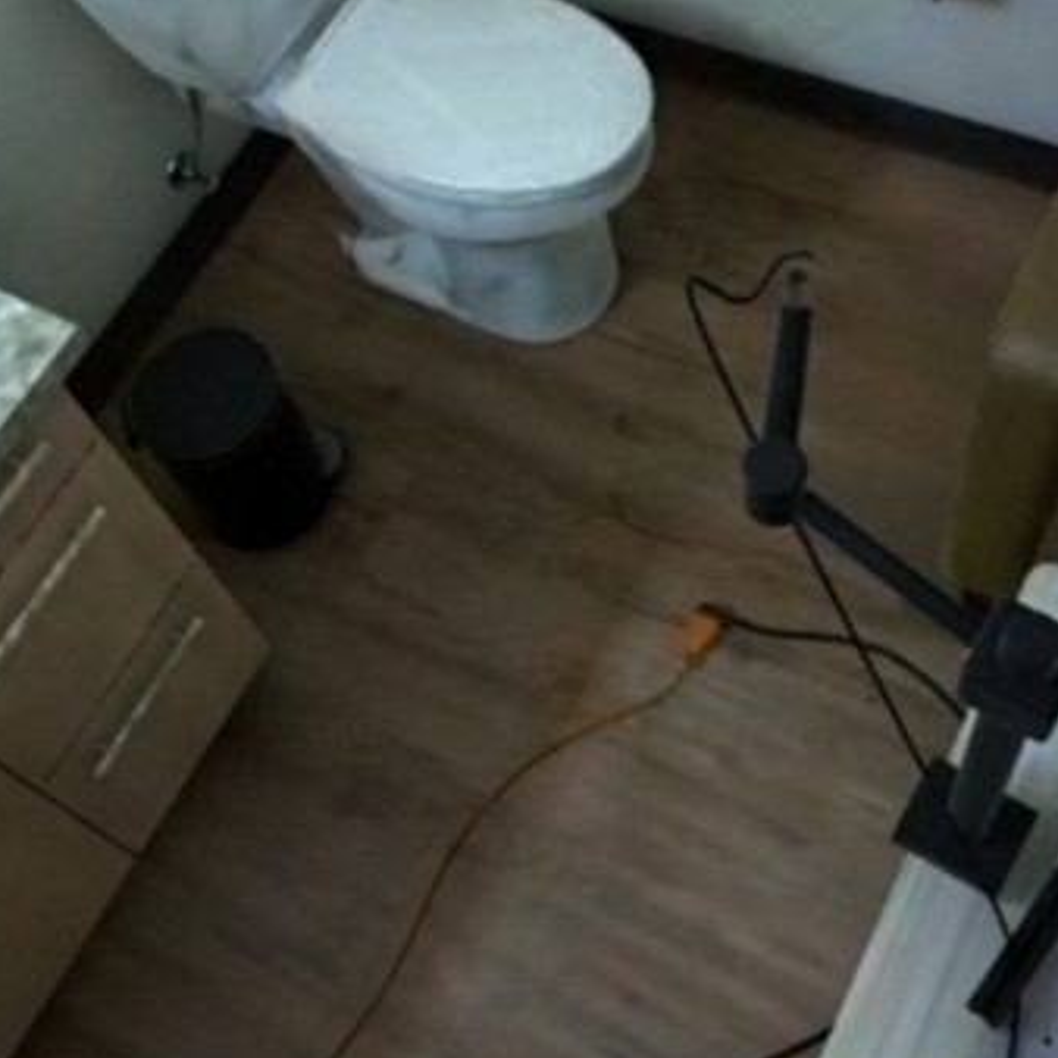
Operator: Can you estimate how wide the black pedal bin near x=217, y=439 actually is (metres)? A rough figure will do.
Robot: 0.2 m.
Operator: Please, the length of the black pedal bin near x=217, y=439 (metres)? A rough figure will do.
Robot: 0.4 m.
